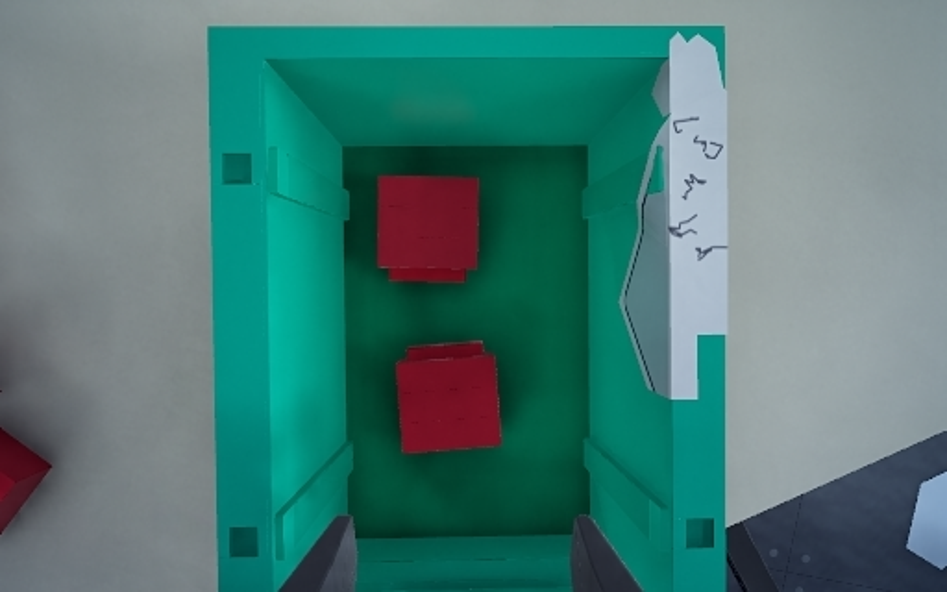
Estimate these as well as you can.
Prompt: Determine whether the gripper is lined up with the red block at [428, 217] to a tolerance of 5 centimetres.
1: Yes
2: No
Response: 1

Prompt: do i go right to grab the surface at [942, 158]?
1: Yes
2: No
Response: 1

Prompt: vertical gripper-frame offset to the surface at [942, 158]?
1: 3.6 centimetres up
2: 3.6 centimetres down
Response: 1

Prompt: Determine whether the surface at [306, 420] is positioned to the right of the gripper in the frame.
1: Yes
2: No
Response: 2

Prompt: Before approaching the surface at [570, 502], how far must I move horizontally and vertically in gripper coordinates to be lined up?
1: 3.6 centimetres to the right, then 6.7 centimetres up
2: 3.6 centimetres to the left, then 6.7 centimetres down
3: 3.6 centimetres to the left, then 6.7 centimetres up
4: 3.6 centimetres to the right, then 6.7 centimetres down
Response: 4

